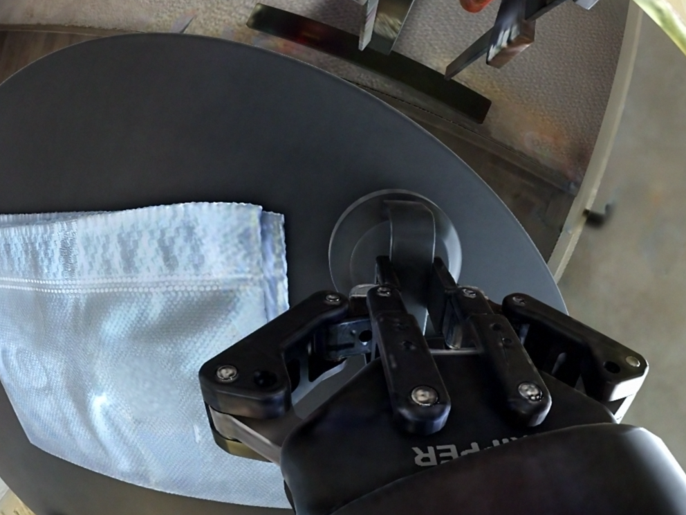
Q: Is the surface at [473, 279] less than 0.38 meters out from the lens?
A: Yes
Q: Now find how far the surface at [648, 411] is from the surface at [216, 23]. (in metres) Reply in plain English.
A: Looks like 1.451 meters.
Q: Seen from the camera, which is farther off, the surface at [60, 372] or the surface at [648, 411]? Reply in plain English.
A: That's the surface at [648, 411].
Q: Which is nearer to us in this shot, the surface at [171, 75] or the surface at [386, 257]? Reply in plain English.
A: Pretty sure it's the surface at [386, 257].
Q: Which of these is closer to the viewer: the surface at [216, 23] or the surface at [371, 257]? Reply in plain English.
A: The surface at [371, 257].
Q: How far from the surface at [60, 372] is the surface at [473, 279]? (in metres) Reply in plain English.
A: roughly 0.419 meters
